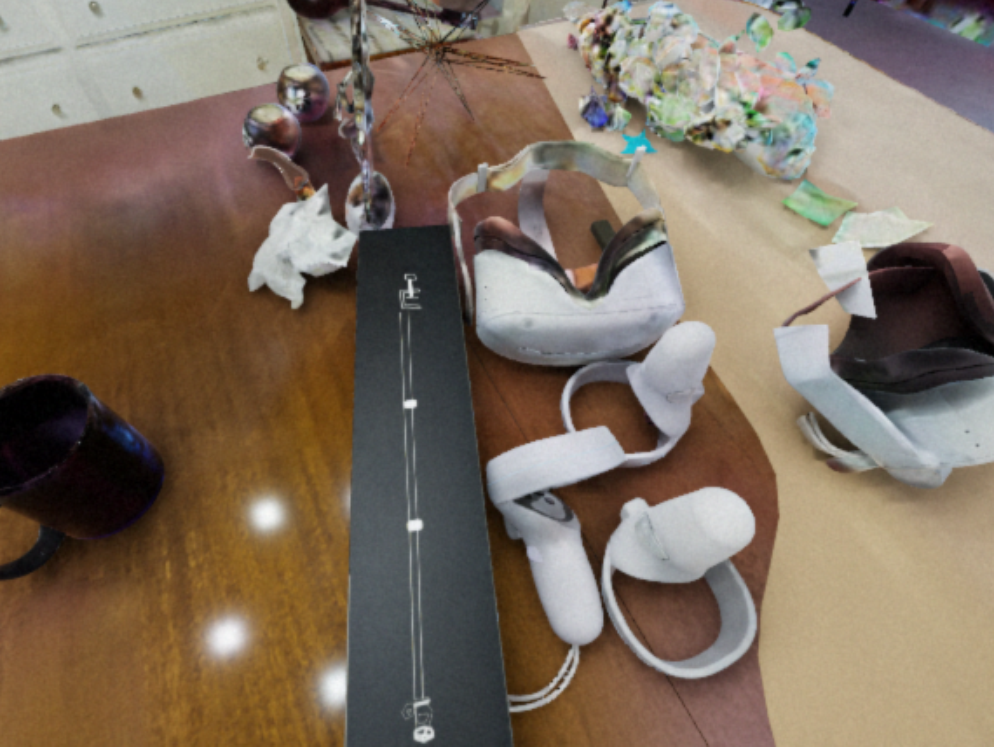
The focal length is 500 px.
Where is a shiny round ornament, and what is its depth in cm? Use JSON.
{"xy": [304, 100], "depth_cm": 61.6}
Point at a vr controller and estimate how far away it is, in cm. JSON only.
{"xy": [674, 543], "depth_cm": 28.1}
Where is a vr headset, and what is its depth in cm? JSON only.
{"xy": [911, 384], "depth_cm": 31.9}
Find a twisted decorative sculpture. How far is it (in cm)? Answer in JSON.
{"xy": [368, 206], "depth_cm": 49.5}
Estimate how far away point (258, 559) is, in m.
0.35
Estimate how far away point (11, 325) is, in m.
0.47
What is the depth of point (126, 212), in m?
0.55
